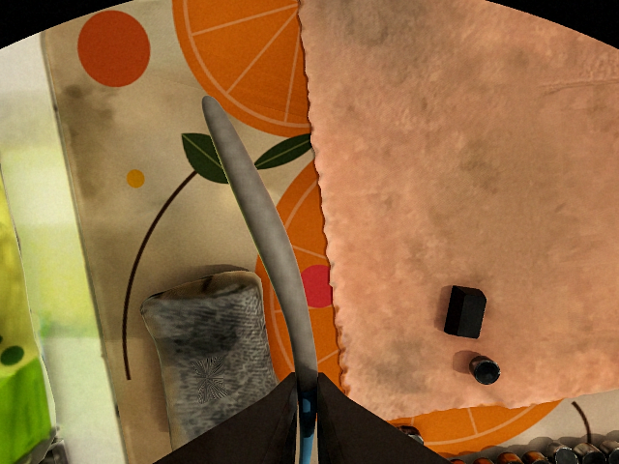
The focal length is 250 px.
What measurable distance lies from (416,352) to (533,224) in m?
0.113

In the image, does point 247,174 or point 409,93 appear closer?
point 247,174

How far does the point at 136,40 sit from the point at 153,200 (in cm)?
10.0

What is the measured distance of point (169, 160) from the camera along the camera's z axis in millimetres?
165

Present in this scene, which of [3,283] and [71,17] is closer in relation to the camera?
[71,17]

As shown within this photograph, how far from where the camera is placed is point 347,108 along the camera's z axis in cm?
16.0

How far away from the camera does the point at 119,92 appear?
16.2cm

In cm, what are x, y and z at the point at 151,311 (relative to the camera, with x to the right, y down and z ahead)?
(-9.1, 4.6, 14.7)

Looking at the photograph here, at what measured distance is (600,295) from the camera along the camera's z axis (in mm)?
168

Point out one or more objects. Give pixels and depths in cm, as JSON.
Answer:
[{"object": "black rectangular keycap", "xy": [463, 316], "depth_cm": 15.9}, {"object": "long curved grey utensil", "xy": [303, 350], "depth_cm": 9.4}]

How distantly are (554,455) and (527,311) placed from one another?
98mm

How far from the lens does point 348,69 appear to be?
158 mm

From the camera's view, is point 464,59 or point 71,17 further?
point 464,59

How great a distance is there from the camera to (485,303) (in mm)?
158

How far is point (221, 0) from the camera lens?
0.516 ft

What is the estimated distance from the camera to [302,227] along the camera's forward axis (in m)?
0.168

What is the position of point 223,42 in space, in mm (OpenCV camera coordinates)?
(-54, -119, 159)

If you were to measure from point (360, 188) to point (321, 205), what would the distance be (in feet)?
0.089
